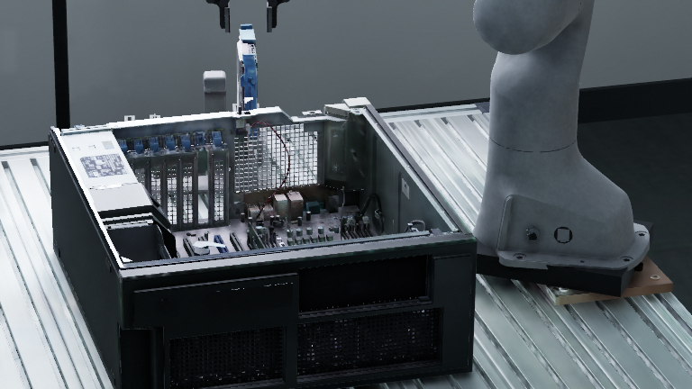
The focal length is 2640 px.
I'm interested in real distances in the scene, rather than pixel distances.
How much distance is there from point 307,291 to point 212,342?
0.123 meters

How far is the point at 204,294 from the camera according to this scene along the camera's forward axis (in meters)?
2.951

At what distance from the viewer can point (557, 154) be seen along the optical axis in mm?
3271

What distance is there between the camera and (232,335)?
9.844ft

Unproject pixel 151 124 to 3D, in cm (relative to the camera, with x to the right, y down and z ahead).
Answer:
(-24.5, -8.8, 333.3)

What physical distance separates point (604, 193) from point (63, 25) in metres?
1.736

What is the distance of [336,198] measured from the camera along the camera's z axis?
3447 mm

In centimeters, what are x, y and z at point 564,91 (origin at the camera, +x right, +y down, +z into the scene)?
(26.8, -12.7, 324.3)

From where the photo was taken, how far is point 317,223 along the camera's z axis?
3.424 m

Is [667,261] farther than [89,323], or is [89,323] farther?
[667,261]

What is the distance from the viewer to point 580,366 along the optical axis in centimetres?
315.1

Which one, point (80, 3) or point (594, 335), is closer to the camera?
point (594, 335)

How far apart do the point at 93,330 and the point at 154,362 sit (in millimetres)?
189

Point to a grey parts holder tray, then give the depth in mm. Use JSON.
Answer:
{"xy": [212, 104], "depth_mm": 3576}

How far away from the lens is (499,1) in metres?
3.123

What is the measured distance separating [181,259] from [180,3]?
2661 millimetres

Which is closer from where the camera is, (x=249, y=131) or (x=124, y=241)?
(x=124, y=241)

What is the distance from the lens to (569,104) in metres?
3.255
